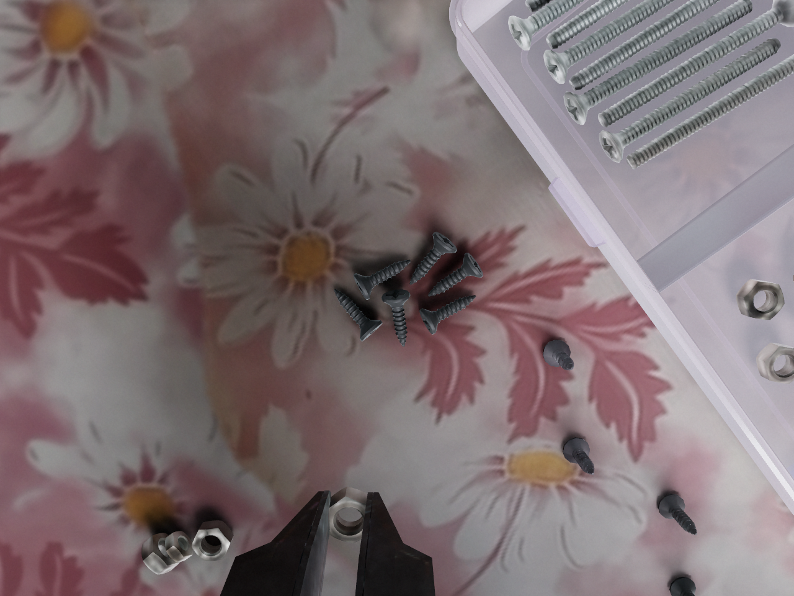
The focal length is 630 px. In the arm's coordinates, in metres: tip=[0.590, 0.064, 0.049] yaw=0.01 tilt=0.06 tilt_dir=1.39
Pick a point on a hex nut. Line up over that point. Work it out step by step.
Hex nut: at (201, 547)
Spot straight below the gripper: (359, 425)
Gap right in the image ≈ -0.047 m
Gap up in the image ≈ -0.037 m
Image right, in the arm's axes = (cos(yaw), sin(yaw)) = (cos(0.01), sin(0.01)) = (1.000, 0.010)
Image up, in the arm's axes = (-sin(yaw), cos(yaw)) = (-0.010, 1.000)
Move = gap right · image right + gap up · image up = -0.047 · (1.000, 0.010) + (-0.037) · (-0.010, 1.000) = (-0.047, -0.037) m
Target = tip + move = (0.590, 0.064) + (-0.047, -0.037) = (0.543, 0.027) m
Length of the move = √((-0.047)² + (-0.037)²) = 0.060 m
Lined up to begin with (within 0.02 m)? 0.060 ≥ 0.02, so no
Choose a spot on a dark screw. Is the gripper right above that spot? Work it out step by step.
Dark screw: at (451, 308)
Spot straight below the gripper: (359, 425)
Gap right in the image ≈ 0.026 m
Gap up in the image ≈ 0.036 m
Image right, in the arm's axes = (cos(yaw), sin(yaw)) = (cos(0.01), sin(0.01)) = (1.000, 0.010)
Image up, in the arm's axes = (-sin(yaw), cos(yaw)) = (-0.010, 1.000)
Move = gap right · image right + gap up · image up = 0.026 · (1.000, 0.010) + 0.036 · (-0.010, 1.000) = (0.026, 0.036) m
Target = tip + move = (0.590, 0.064) + (0.026, 0.036) = (0.616, 0.100) m
Length of the move = √(0.026² + 0.036²) = 0.044 m
Lined up (within 0.02 m)? 0.044 ≥ 0.02, so no
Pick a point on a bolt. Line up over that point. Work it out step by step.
Bolt: at (620, 55)
Spot straight below the gripper: (359, 425)
Gap right in the image ≈ 0.069 m
Gap up in the image ≈ 0.103 m
Image right, in the arm's axes = (cos(yaw), sin(yaw)) = (cos(0.01), sin(0.01)) = (1.000, 0.010)
Image up, in the arm's axes = (-sin(yaw), cos(yaw)) = (-0.010, 1.000)
Move = gap right · image right + gap up · image up = 0.069 · (1.000, 0.010) + 0.103 · (-0.010, 1.000) = (0.068, 0.104) m
Target = tip + move = (0.590, 0.064) + (0.068, 0.104) = (0.658, 0.168) m
Length of the move = √(0.068² + 0.104²) = 0.124 m
Lined up to begin with (within 0.02 m)? 0.124 ≥ 0.02, so no
